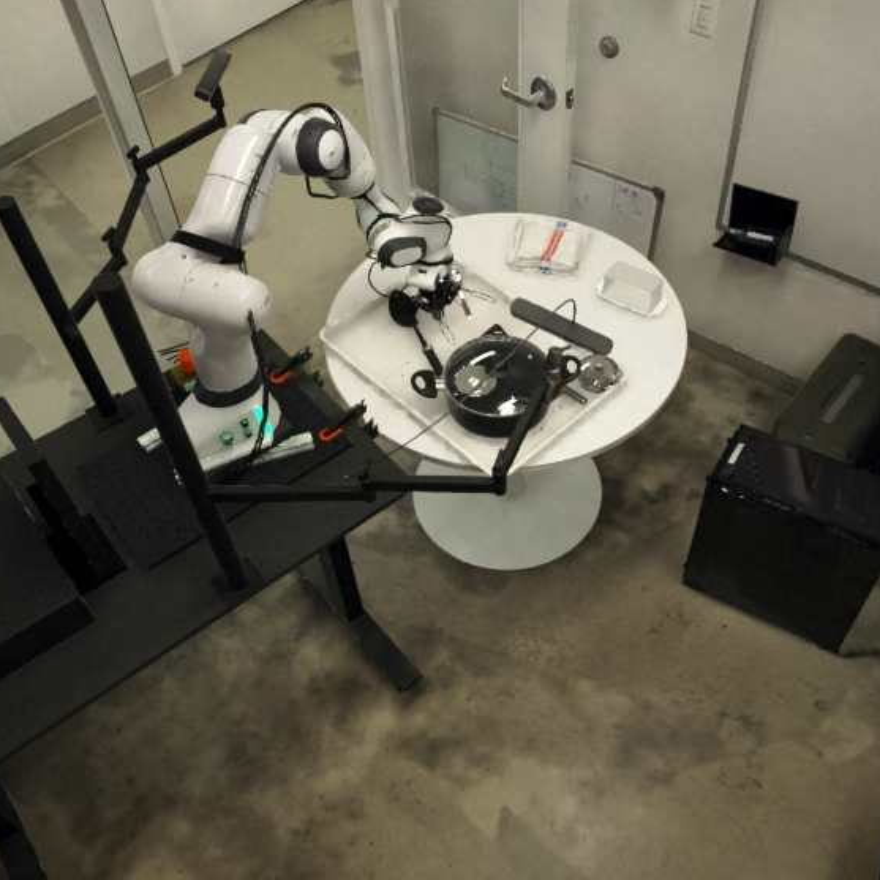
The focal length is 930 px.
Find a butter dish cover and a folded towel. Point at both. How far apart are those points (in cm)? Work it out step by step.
Butter dish cover: pixel (643, 294), depth ≈ 229.7 cm
Folded towel: pixel (549, 250), depth ≈ 246.1 cm
Difference across the image ≈ 26.5 cm
Depth difference = 246.1 − 229.7 = 16.4 cm
Total distance = √(difference across the image² + depth difference²) = √(26.5² + 16.4²) = 31.2 cm
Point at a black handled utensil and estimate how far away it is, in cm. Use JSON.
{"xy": [403, 307], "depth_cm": 236.5}
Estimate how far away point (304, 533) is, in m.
1.753
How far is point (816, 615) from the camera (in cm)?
241.6
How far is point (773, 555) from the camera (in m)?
2.343
